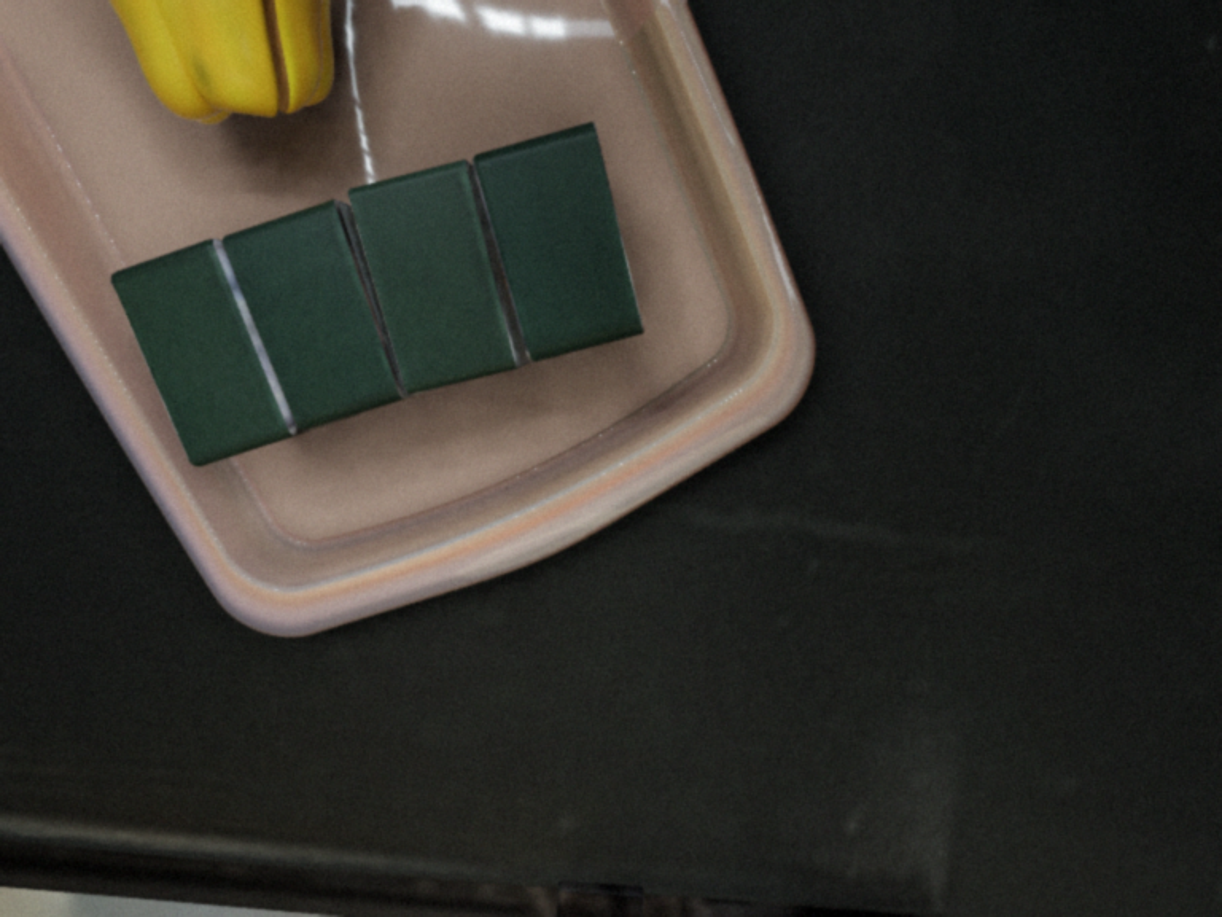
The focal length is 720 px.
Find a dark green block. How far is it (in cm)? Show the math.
Location: (225, 373)
Endpoints: (189, 245), (275, 442)
Size in pixels = sqrt((275 - 189)^2 + (442 - 245)^2) = 215 px
Actual size ≈ 3.7 cm
Depth = focal length * actual size / size in pixels = 720 * 3.7 / 215 = 12.4 cm
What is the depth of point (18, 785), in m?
0.19
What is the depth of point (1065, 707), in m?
0.18
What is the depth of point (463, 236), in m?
0.12
